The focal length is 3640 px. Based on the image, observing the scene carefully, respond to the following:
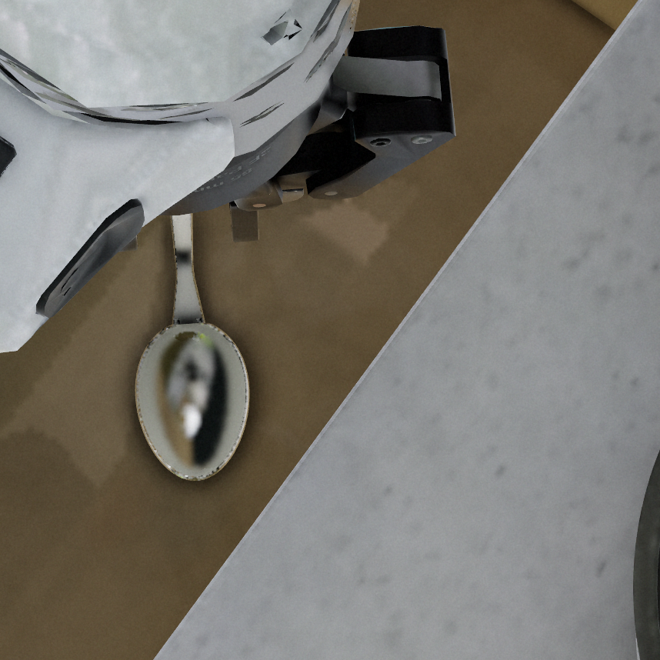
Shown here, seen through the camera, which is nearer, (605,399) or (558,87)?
(605,399)

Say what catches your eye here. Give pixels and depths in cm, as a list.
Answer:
- spoon [178, 407]: 111.1 cm

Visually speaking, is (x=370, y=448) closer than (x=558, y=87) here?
Yes

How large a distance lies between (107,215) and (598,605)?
0.24 m

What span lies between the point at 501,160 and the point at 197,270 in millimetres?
100

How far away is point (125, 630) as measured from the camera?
1103 millimetres

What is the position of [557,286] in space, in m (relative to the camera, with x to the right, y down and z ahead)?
(0.059, -0.011, 0.947)

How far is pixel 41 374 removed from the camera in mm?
1117

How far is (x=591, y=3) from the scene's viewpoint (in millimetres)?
1125

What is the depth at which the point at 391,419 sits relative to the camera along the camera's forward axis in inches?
37.06

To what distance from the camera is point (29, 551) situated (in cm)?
110.8

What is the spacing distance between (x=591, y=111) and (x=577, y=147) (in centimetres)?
1.1

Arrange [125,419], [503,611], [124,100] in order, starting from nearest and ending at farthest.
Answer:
[124,100]
[503,611]
[125,419]

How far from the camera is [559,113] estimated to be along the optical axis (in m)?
0.96

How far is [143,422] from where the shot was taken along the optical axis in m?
1.10

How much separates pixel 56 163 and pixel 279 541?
0.22m

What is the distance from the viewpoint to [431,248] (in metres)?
1.12

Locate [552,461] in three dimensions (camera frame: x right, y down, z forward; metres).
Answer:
(0.058, 0.034, 0.939)
